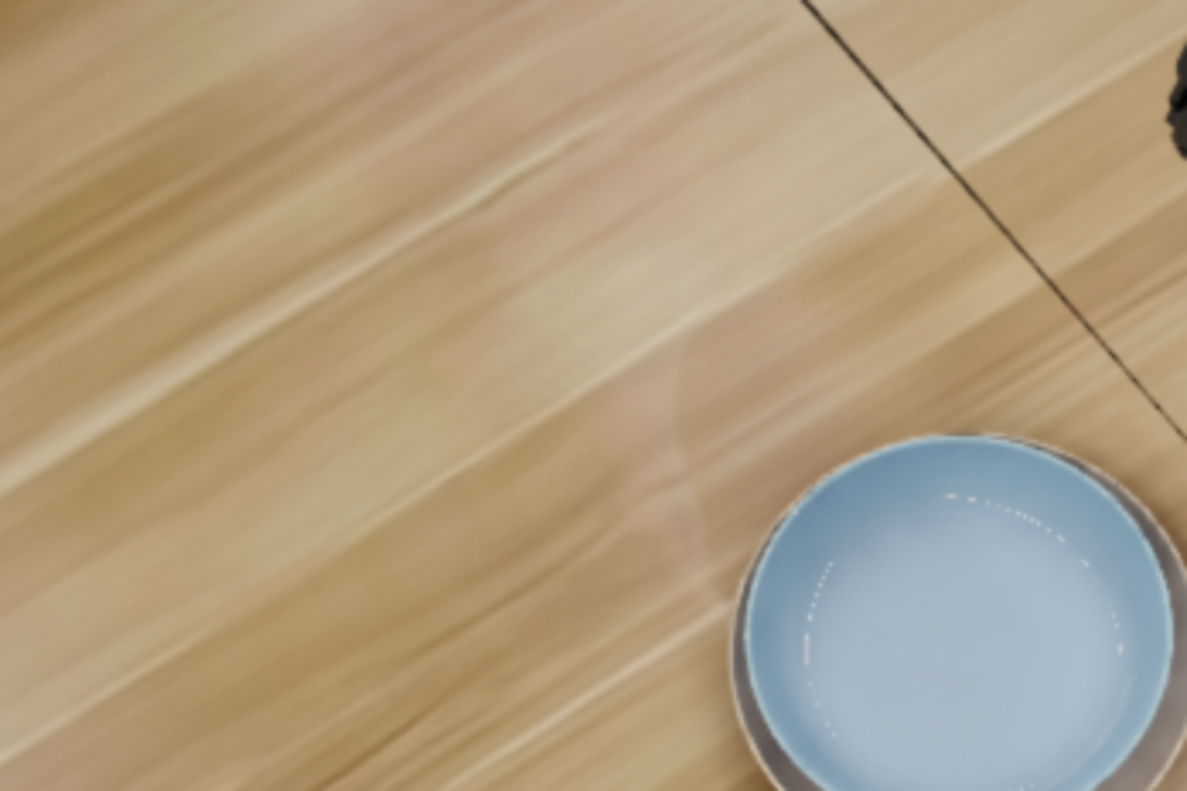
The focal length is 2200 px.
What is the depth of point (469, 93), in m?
1.165
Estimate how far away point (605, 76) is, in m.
1.167
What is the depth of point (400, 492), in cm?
107.3
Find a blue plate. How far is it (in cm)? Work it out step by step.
Location: (953, 680)
Opposite edges: (743, 635), (1172, 635)
Span in the image = 1172 - 743 = 429 px
True span ≈ 19.5 cm
Distance = focal length * true span / span in the image = 2200 * 19.5 / 429 = 100.0 cm
